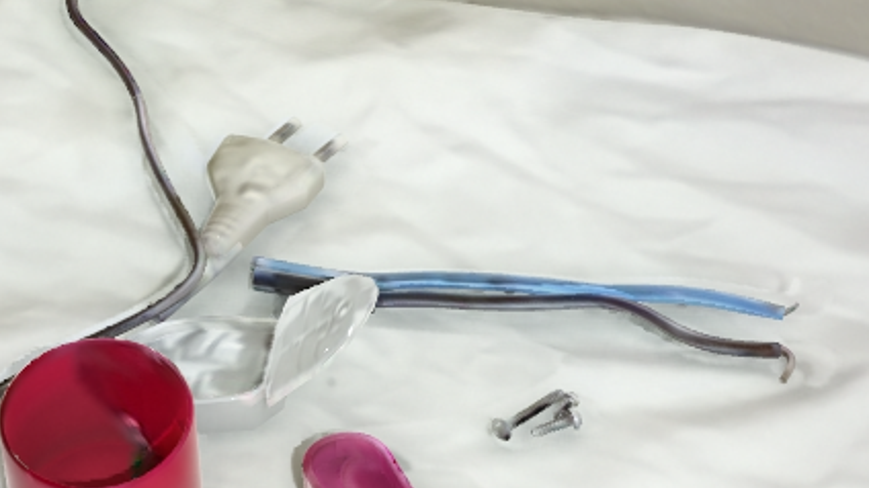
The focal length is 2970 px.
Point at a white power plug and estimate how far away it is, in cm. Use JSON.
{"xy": [255, 183], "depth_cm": 92.9}
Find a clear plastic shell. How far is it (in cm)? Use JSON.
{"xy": [281, 357], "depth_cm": 86.1}
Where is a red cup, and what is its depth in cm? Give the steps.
Position in the image: (111, 431)
Edges: (6, 474), (198, 452)
Span in pixels = √((198 − 6)² + (474 − 452)²) = 193 px
Actual span ≈ 5.3 cm
Depth = focal length × actual span ÷ span in pixels = 2970 × 5.3 ÷ 193 = 81.6 cm
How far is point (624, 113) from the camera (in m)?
0.95
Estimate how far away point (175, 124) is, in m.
0.97
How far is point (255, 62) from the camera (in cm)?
98.9
